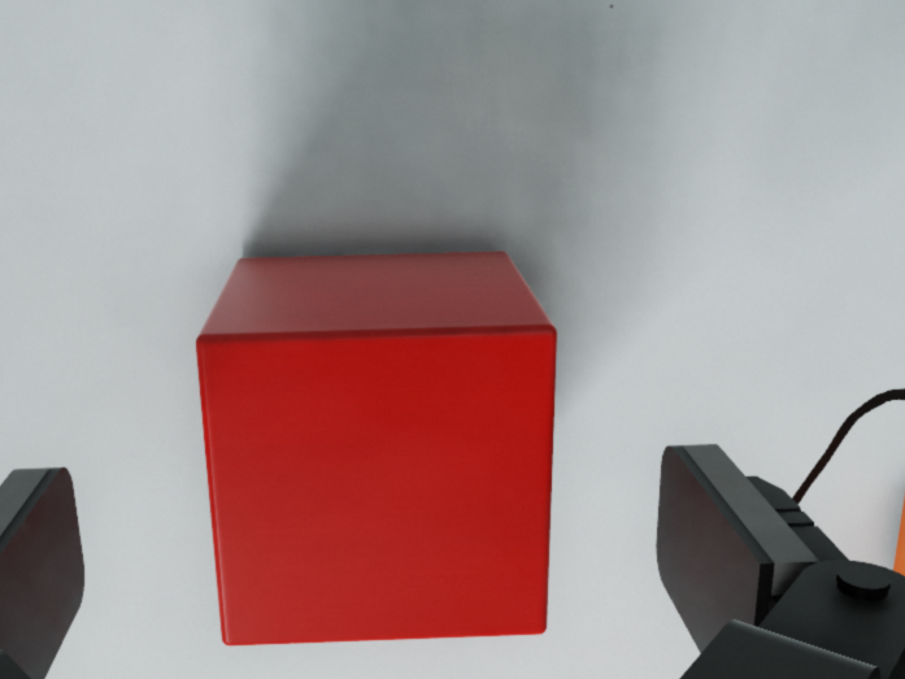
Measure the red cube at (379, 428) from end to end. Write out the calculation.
True size ≈ 6.5 cm
Opposite edges: (373, 254), (387, 639)
Apparent size = √((387 − 373)² + (639 − 254)²) = 385 px
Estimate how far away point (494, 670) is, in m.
0.216
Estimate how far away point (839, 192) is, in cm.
18.5
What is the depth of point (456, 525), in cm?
14.7
